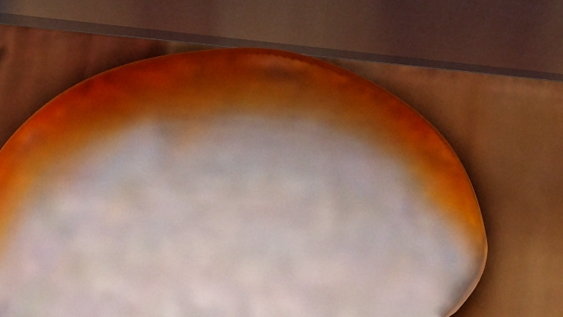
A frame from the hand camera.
**For this image, determine the depth of the spot at pixel column 195, row 77.**
8.7cm

**Which object, the spot at pixel column 508, row 159 or the spot at pixel column 81, row 290, has more distance to the camera?**
the spot at pixel column 508, row 159

**10cm: is the spot at pixel column 212, row 229 farther than that from the camera? Answer yes or no.**
no

**Guess how far the spot at pixel column 111, row 174 is from the lens.**
8.4cm

**How far into the scene is the spot at pixel column 452, row 290, counting from the camera?**
8.0cm

**What's the depth to the spot at pixel column 486, row 193?**
10.3cm

**Not the pixel distance, the real one: how far is the spot at pixel column 111, row 174 from the spot at pixel column 452, row 290?**
3.9cm

